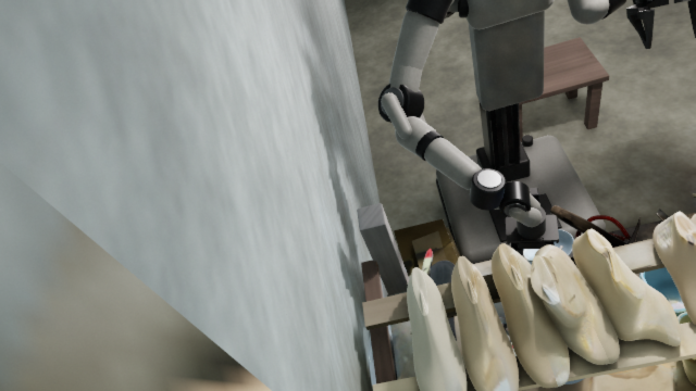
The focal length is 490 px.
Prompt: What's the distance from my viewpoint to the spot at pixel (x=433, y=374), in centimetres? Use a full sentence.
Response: Looking through the camera, the spot at pixel (x=433, y=374) is about 79.8 centimetres away.

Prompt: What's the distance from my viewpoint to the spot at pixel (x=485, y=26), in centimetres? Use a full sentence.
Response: Looking through the camera, the spot at pixel (x=485, y=26) is about 113.8 centimetres away.

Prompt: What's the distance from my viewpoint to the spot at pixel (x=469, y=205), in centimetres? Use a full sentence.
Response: Looking through the camera, the spot at pixel (x=469, y=205) is about 175.7 centimetres away.

